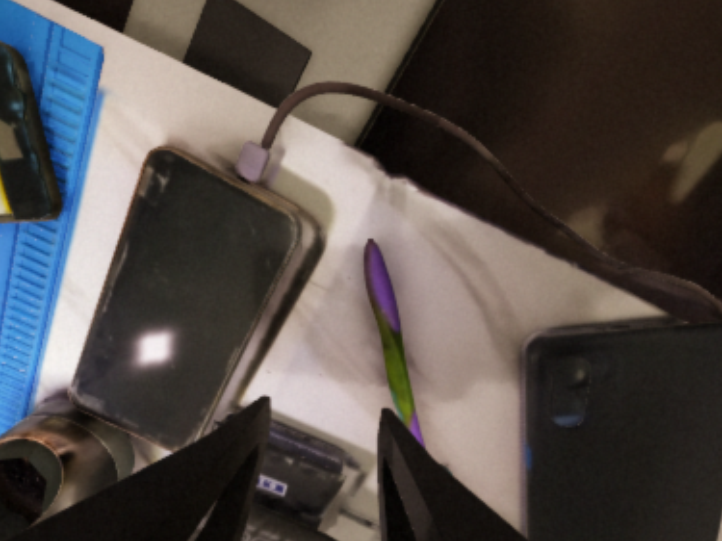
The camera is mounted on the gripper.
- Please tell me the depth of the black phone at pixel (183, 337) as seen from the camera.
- It's 16 cm away.
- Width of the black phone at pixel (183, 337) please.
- Around 8 cm across.
